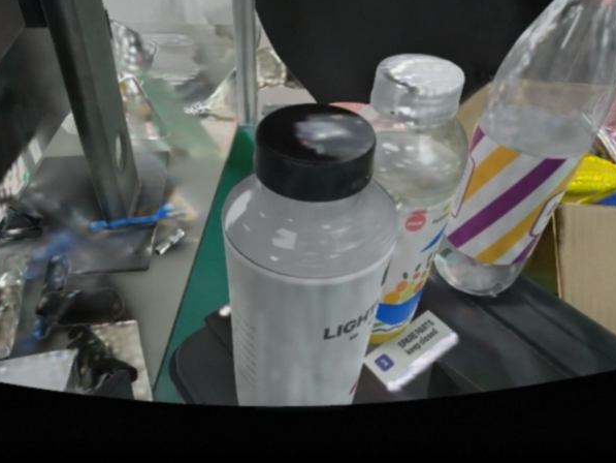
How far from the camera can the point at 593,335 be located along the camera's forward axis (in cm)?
33.0

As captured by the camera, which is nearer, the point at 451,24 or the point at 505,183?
the point at 505,183

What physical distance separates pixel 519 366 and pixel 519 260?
0.069 m

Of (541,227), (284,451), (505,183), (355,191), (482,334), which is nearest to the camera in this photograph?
(284,451)

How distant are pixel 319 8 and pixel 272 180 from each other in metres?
0.685

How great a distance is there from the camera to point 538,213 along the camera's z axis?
0.287 m

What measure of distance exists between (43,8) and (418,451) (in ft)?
1.512

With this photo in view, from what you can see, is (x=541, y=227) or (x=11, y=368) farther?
(x=11, y=368)

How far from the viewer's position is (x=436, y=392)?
133 mm

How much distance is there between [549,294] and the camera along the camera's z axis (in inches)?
13.98

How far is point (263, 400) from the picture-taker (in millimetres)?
216

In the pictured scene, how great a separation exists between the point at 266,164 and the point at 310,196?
17 mm

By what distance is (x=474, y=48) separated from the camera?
0.797 meters

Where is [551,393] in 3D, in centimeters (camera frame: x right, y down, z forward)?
(0.8, 0.6, 1.6)

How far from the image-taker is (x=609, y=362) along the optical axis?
0.312 meters

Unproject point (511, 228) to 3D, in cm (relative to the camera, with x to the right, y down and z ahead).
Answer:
(12.7, -0.2, 29.5)

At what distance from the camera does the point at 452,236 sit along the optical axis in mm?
326

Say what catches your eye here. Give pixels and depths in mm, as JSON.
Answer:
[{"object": "red capped water bottle", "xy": [548, 73], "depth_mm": 236}]
